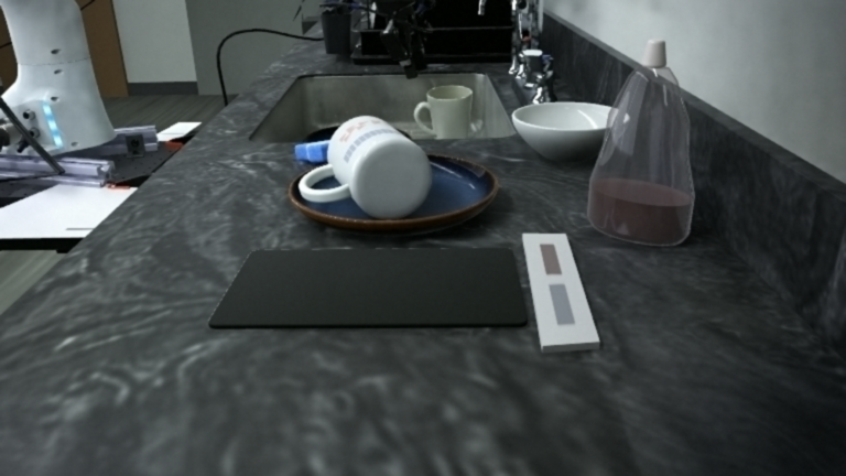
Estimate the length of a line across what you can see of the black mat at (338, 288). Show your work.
True span: about 23.7 cm
Endpoints: (228, 289), (520, 287)
Span in pixels = sqrt((520 - 228)^2 + (289 - 287)^2) = 292 px
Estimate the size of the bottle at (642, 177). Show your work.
True span: about 15.5 cm
Endpoints: (637, 243), (652, 68)
Span in pixels = sqrt((652 - 637)^2 + (243 - 68)^2) = 176 px
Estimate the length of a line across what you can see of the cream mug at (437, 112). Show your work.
True span: about 11.1 cm
Endpoints: (414, 112), (470, 112)
Span in pixels = 470 - 414 = 56 px
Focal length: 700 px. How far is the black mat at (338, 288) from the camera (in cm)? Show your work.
Depth = focal length * true span / span in pixels = 700 * 23.7 / 292 = 56.8 cm
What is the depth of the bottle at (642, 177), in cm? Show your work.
Depth = focal length * true span / span in pixels = 700 * 15.5 / 176 = 61.6 cm
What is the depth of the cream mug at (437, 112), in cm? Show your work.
Depth = focal length * true span / span in pixels = 700 * 11.1 / 56 = 138.8 cm
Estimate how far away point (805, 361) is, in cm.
46.6
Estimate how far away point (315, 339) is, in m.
0.50
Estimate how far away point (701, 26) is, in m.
0.73
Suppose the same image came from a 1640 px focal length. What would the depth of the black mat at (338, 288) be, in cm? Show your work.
Depth = focal length * true span / span in pixels = 1640 * 23.7 / 292 = 133.1 cm
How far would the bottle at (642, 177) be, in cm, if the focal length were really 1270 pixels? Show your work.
Depth = focal length * true span / span in pixels = 1270 * 15.5 / 176 = 111.8 cm
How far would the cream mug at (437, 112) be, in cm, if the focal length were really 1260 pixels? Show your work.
Depth = focal length * true span / span in pixels = 1260 * 11.1 / 56 = 249.8 cm
